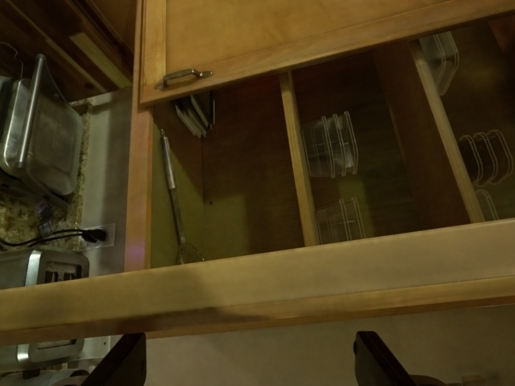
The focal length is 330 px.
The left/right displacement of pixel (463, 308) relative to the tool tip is 11.2 inches right.
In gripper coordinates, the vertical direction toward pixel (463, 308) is down.
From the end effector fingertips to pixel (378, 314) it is 15.2 inches.
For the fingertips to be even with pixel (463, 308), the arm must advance 11.7 inches.
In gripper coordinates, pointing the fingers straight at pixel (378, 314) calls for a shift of 6.9 inches right and 5.0 inches down.
